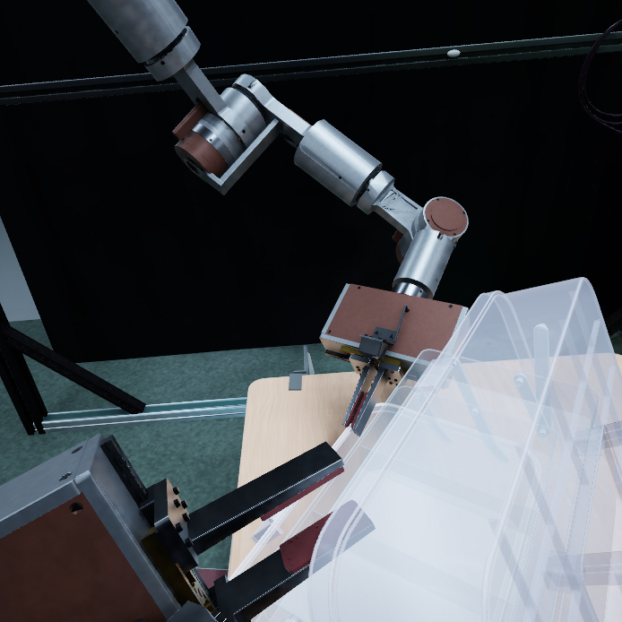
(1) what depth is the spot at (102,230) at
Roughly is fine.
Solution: 1.8 m
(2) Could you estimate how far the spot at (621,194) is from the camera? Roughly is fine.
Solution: 1.7 m
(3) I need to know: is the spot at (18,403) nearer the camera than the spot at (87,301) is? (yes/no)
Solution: yes
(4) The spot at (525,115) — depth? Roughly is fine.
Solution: 1.6 m
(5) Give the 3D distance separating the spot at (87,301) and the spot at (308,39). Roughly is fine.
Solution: 1.2 m
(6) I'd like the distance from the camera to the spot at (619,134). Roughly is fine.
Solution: 1.6 m
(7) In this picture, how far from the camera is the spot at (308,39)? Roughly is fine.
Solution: 1.5 m
